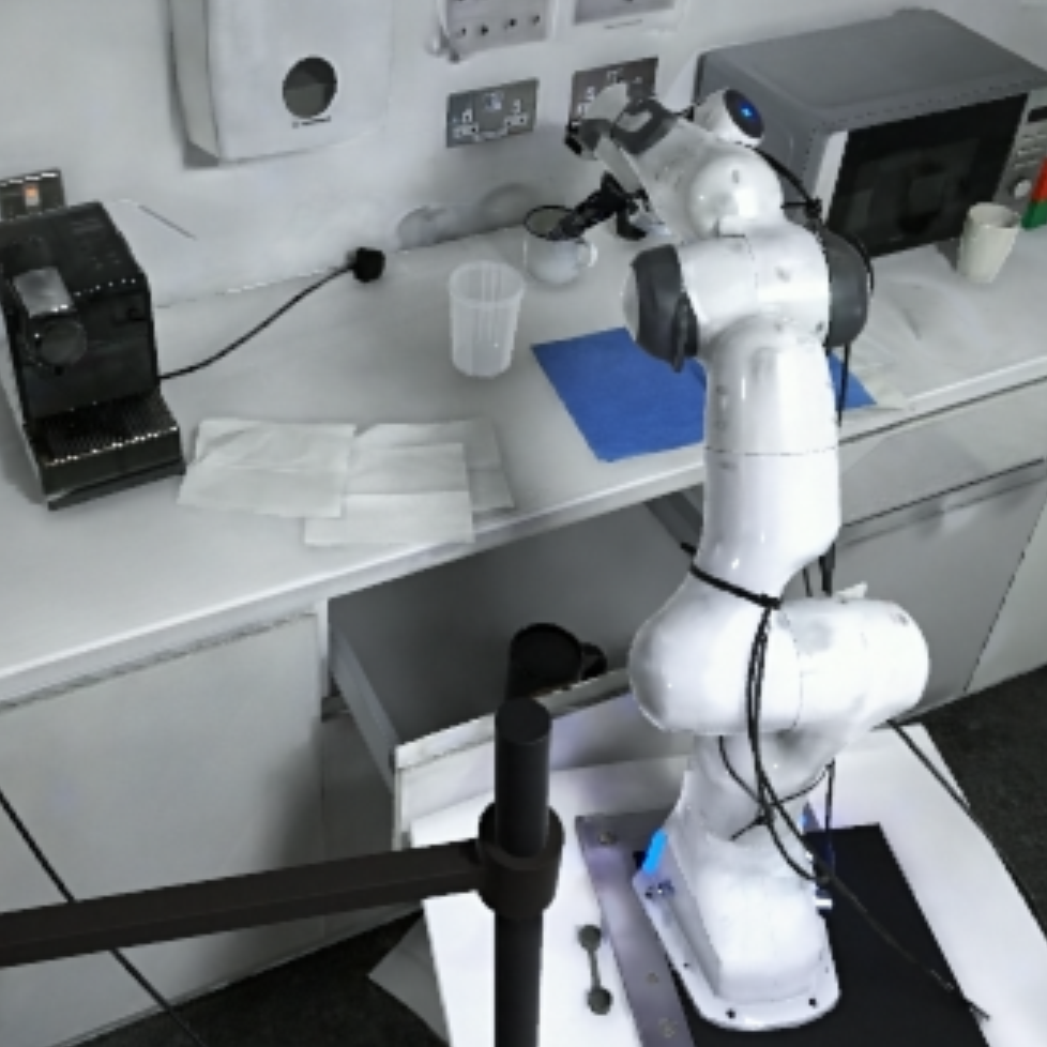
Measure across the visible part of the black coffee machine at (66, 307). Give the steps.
Actual size ≈ 24.8 cm
Edges: (46, 211), (88, 404)
Size in pixels = √((88 - 46)² + (404 - 211)²) = 198 px
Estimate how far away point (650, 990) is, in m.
1.289
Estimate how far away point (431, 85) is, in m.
1.912
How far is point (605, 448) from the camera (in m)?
1.698
